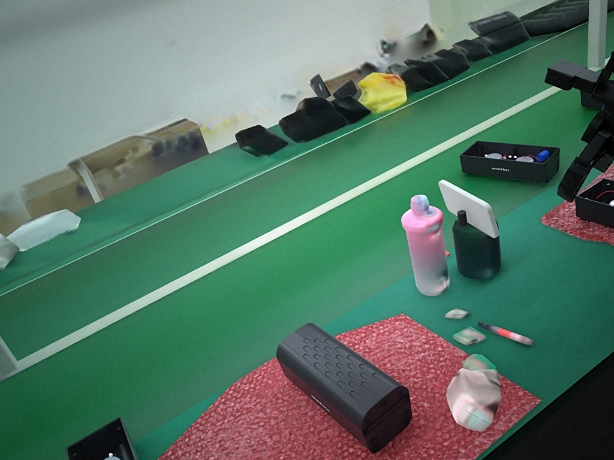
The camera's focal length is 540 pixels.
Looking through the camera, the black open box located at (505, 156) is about 1.373 metres away.
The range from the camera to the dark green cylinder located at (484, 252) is 1.027 metres.
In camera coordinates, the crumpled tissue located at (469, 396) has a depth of 0.784 metres.
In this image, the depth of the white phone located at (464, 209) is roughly 1.020 metres.
